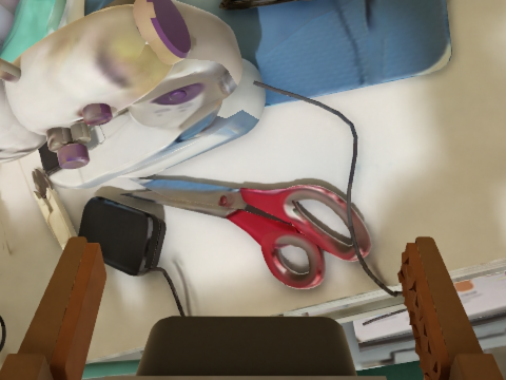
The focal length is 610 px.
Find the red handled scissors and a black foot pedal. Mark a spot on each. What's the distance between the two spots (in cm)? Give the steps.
Red handled scissors: at (191, 195), depth ~ 56.3 cm
Black foot pedal: at (136, 229), depth ~ 56.2 cm
Difference in the image plane ~ 5.9 cm
Depth difference = 56.3 - 56.2 = 0.1 cm
Straight-line distance = sqrt(difference in the image plane**2 + depth difference**2) = sqrt(5.9**2 + 0.1**2) = 5.9 cm
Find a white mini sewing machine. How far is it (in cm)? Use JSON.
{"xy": [141, 116], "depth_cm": 50.2}
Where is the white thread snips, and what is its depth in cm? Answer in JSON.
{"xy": [58, 222], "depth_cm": 62.4}
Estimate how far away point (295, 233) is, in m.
0.509
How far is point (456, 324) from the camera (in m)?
0.126
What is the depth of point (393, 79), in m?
0.502
